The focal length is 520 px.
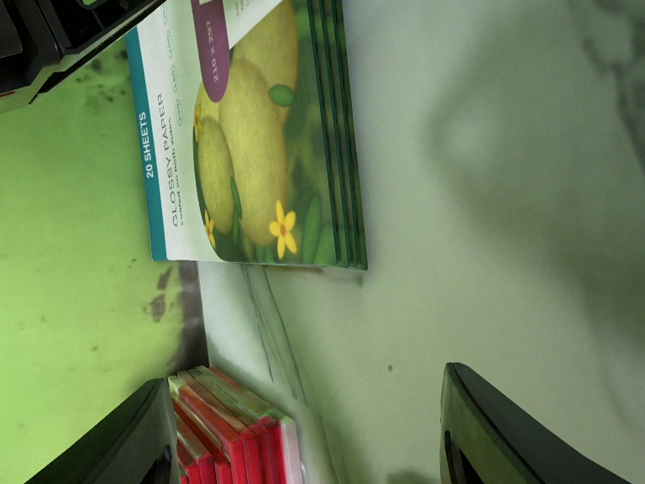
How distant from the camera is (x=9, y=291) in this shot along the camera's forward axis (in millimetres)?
450

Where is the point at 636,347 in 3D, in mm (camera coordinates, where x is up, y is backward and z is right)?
(-28, -139, 83)

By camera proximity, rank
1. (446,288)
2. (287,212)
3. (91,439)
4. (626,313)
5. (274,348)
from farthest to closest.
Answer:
(274,348) → (287,212) → (446,288) → (626,313) → (91,439)

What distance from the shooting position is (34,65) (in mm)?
160

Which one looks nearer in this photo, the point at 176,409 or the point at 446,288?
the point at 446,288

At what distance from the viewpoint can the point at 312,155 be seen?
0.237m

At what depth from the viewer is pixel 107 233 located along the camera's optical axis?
0.487 meters

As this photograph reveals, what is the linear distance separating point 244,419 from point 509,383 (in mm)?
235

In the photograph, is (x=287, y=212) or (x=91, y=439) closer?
(x=91, y=439)

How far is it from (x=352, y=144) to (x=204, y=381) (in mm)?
302

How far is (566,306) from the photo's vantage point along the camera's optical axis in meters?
0.156

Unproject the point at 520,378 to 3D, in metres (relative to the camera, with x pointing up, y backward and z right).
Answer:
(-0.046, -0.176, 0.066)

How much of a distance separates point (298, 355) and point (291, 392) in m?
0.035

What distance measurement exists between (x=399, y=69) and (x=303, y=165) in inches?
2.46

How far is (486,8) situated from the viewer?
168 mm

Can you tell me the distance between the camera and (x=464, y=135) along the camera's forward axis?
0.601ft

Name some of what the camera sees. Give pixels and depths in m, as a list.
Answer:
- photo paper pack (332,47): 0.238 m
- small red packet (242,402): 0.396 m

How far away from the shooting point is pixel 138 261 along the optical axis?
1.643ft
